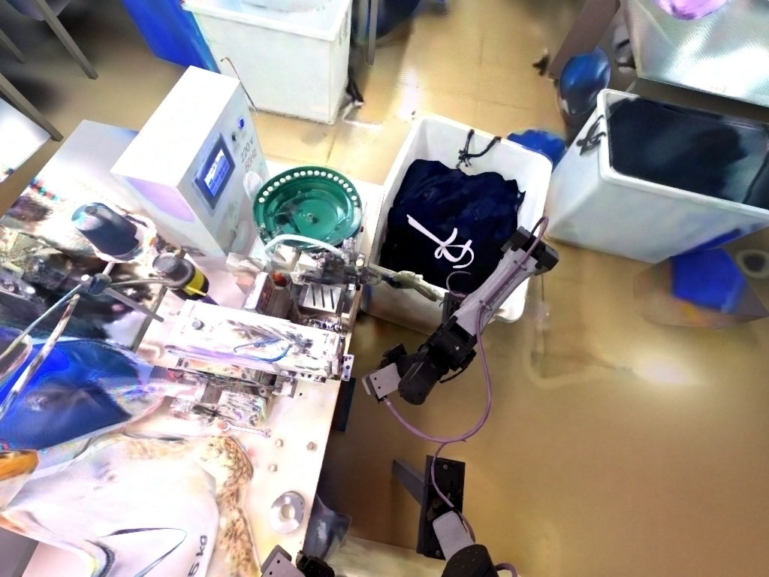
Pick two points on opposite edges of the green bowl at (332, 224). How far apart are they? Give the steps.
Actual span: about 29.1 cm
Opposite edges: (253, 205), (362, 208)
Span in the image = sqrt((362 - 253)^2 + (208 - 205)^2) = 109 px
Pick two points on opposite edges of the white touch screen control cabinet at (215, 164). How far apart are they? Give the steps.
Actual span: about 36.8 cm
Opposite edges: (165, 230), (251, 118)
Span in the image = sqrt((251 - 165)^2 + (230 - 118)^2) = 141 px
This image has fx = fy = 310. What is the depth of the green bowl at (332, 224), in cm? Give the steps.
Distance = focal length * actual span / span in the image = 310 * 29.1 / 109 = 82.8 cm
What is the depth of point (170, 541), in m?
0.552
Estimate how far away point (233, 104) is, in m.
0.754
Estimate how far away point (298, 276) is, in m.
0.761
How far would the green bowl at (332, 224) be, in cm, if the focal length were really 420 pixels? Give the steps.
Distance = focal length * actual span / span in the image = 420 * 29.1 / 109 = 112.1 cm
